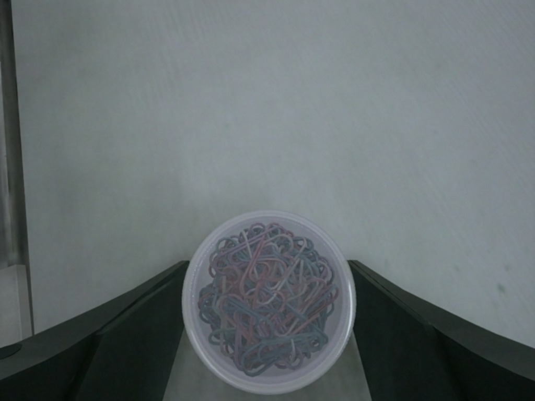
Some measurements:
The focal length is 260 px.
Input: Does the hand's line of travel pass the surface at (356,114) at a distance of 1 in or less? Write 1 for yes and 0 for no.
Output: 0
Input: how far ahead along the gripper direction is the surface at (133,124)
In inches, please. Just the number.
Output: 3.0
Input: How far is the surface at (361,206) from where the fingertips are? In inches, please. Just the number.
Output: 2.3
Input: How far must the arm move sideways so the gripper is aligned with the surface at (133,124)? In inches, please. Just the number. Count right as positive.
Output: -3.2
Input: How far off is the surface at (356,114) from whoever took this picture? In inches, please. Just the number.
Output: 6.2
